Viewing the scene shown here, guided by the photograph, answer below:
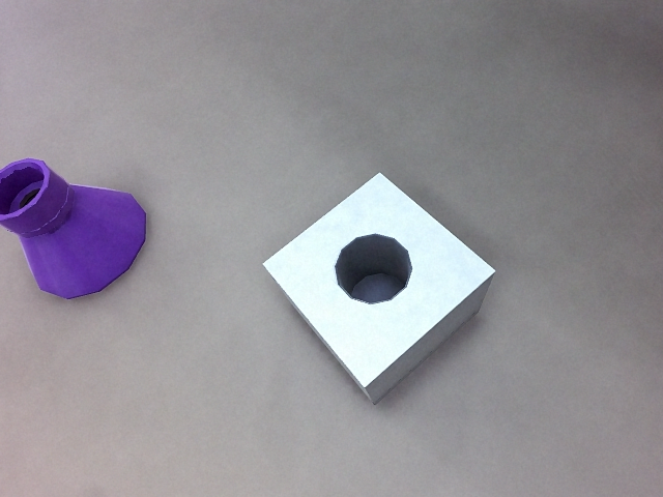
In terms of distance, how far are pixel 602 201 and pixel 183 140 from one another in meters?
0.208

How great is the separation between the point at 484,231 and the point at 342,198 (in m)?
0.065

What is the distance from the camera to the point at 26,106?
0.908 feet

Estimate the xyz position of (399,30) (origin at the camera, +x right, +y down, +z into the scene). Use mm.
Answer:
(39, -127, 250)

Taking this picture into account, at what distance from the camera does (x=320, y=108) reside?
233mm

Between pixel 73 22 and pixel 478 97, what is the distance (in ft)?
0.956

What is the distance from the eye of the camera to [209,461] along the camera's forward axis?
161mm

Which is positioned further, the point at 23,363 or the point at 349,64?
the point at 349,64

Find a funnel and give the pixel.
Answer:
(106,236)

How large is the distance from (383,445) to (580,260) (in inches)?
4.15

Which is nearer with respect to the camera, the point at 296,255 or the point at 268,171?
the point at 296,255

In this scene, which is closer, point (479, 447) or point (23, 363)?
point (479, 447)

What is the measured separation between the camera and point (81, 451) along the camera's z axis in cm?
17.0

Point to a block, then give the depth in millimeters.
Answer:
(405, 305), 133 millimeters

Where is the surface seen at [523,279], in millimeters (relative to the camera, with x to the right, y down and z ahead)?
(77, 12, 172)

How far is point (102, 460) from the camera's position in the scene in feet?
0.549

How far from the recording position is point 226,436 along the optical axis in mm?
164

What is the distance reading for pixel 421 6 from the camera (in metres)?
0.257

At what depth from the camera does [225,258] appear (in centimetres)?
20.0
